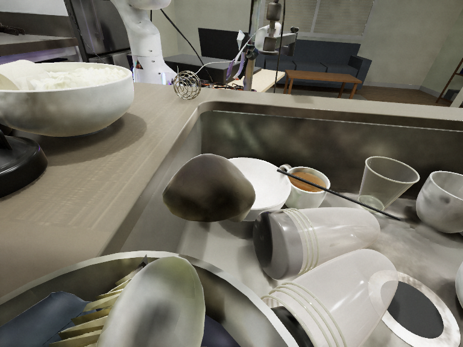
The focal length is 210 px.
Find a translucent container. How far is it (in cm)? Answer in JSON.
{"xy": [343, 231], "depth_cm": 31.3}
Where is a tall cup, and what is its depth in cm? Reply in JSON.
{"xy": [390, 171], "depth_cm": 46.3}
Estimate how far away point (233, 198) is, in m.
0.08
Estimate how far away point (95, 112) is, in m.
0.24
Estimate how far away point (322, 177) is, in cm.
45.3
